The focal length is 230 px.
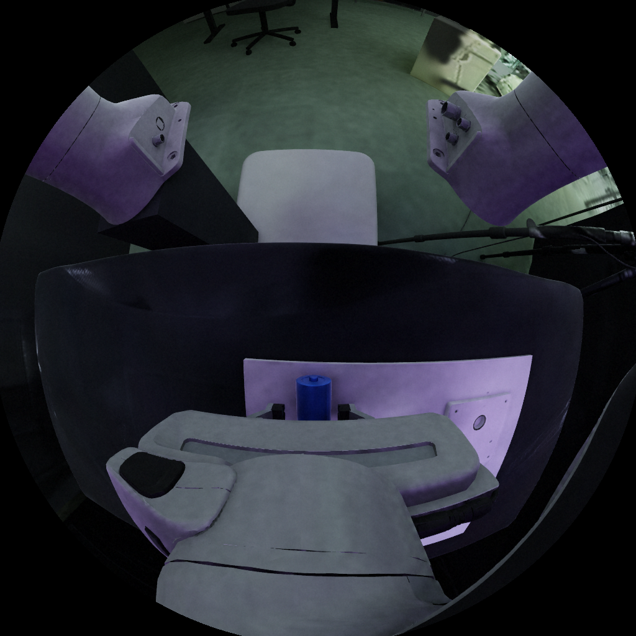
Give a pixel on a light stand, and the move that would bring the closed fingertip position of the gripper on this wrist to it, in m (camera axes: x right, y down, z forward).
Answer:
[541,229], offset (0.493, -0.277, 0.094)

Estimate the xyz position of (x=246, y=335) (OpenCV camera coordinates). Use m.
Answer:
(-0.071, 0.018, 0.218)

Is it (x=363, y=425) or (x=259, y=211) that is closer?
(x=363, y=425)

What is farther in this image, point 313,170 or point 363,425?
point 313,170

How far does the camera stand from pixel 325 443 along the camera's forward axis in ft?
0.37

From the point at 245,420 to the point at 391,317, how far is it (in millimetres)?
164

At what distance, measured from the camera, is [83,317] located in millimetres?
213

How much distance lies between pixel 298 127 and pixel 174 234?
3.558 feet

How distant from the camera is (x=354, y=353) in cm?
22.0

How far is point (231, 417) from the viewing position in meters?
0.14

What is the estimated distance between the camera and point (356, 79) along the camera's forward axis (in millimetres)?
878

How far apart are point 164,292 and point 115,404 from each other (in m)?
0.20

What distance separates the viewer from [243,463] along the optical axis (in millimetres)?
66

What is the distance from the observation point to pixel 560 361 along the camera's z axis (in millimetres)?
226

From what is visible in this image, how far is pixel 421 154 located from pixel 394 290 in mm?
1220

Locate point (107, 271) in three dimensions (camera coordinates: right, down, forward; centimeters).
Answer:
(-29.1, -6.5, 21.1)

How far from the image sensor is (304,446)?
11.0 centimetres

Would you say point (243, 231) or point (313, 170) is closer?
point (243, 231)
